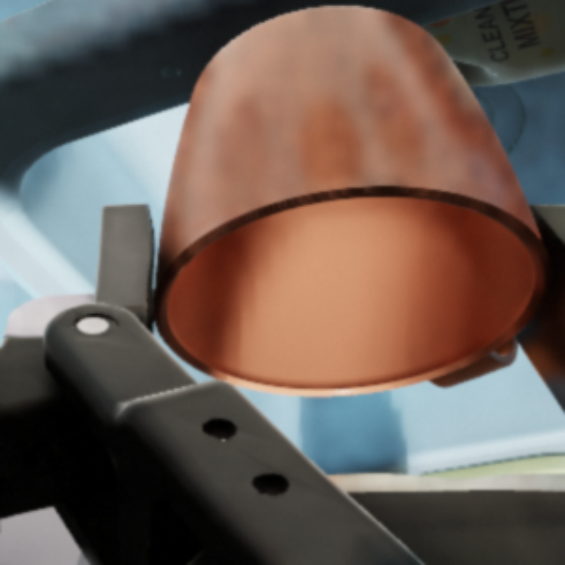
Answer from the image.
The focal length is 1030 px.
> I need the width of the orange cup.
~5.0 cm
